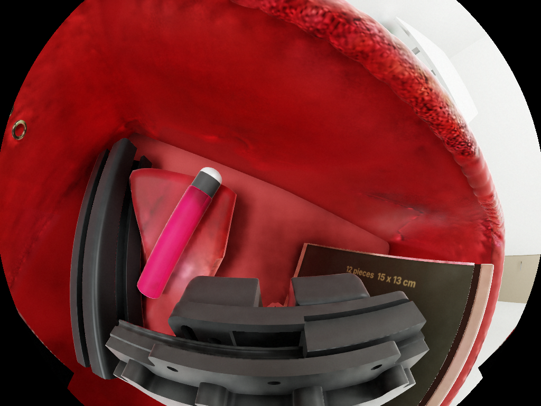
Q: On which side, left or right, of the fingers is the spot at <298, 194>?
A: right
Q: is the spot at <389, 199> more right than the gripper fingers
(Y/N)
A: Y
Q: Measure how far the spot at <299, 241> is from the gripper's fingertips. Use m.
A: about 0.068 meters
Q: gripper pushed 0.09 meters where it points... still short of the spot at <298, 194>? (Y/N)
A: N
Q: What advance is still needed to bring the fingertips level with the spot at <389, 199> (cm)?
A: about 1.1 centimeters
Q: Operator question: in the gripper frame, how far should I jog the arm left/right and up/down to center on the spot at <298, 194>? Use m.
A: right by 0.023 meters, then up by 0.078 meters
